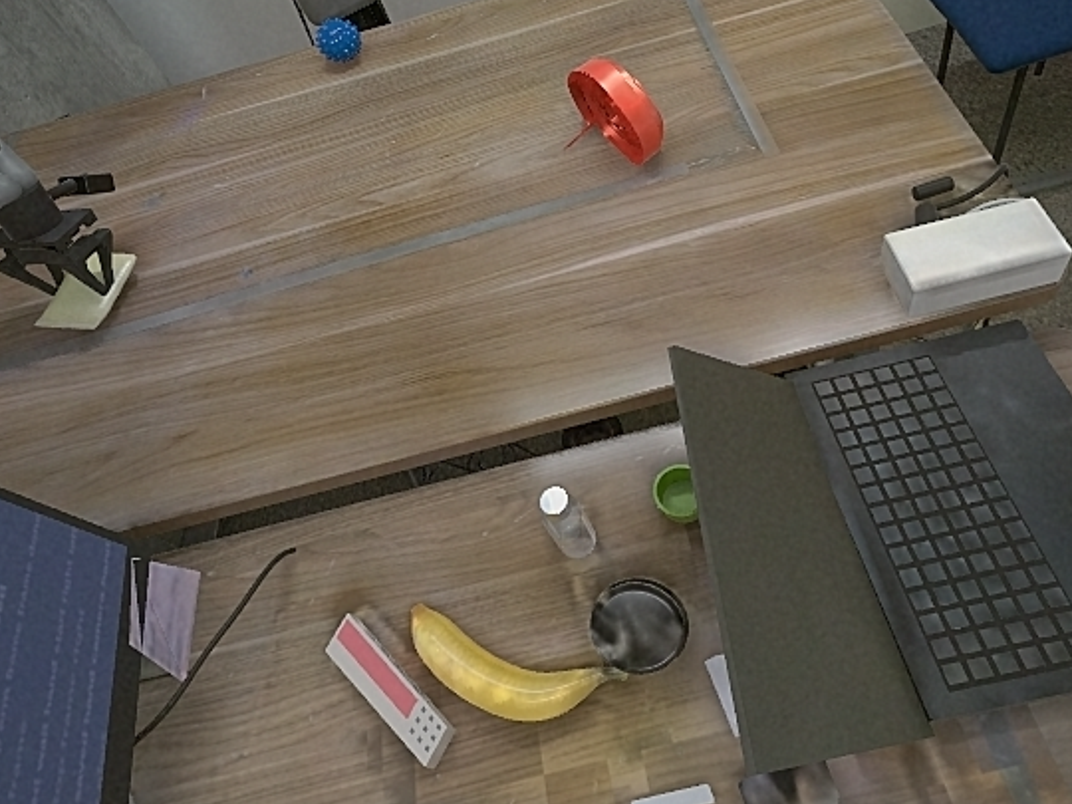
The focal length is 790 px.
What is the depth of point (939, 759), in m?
0.559
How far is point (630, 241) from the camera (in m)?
0.848
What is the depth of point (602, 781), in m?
0.592
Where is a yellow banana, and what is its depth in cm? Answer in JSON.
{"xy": [513, 701], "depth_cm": 60.5}
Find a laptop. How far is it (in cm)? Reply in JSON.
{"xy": [928, 586], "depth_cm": 60.8}
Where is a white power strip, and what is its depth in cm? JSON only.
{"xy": [999, 268], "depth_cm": 68.6}
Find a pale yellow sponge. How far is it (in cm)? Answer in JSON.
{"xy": [82, 302], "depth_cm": 91.4}
